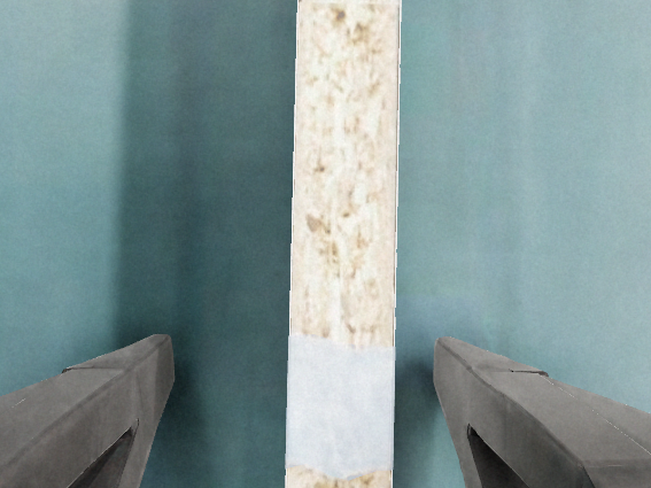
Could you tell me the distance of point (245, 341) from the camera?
0.170 m

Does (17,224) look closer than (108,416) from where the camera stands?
No

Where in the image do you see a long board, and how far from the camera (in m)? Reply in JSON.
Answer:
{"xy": [348, 171], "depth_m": 0.120}

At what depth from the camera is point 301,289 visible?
0.389 ft

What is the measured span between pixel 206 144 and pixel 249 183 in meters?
0.013

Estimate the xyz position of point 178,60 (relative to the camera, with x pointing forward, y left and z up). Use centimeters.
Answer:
(17.5, 3.3, 4.1)

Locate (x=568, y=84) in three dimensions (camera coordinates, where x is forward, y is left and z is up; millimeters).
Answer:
(175, -55, 36)

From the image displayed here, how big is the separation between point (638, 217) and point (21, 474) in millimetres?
138

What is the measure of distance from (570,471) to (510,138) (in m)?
0.097

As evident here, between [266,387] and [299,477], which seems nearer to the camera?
[299,477]

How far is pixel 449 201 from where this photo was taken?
17.3 cm

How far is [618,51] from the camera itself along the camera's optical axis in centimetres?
17.6

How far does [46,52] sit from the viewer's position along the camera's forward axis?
0.572ft

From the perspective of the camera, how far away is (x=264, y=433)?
169 mm

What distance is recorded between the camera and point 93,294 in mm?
170

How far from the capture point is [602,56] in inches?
6.92
